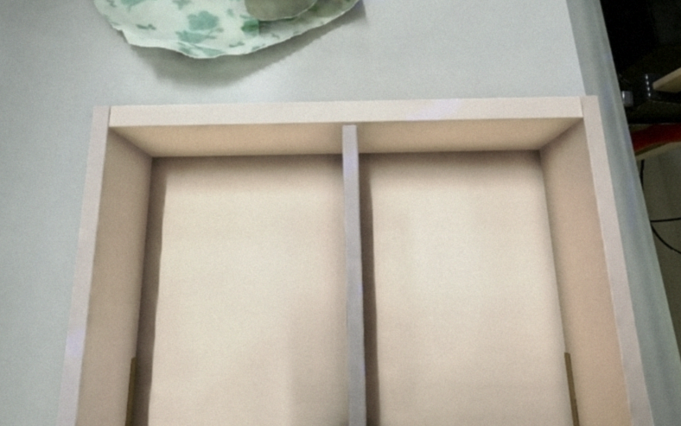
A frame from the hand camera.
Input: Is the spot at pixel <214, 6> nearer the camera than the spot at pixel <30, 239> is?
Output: nope
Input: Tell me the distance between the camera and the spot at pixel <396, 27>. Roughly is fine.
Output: 18 centimeters
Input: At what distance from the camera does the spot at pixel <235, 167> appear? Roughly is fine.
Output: 13 centimeters
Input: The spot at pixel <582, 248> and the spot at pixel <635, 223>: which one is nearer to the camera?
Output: the spot at pixel <582, 248>
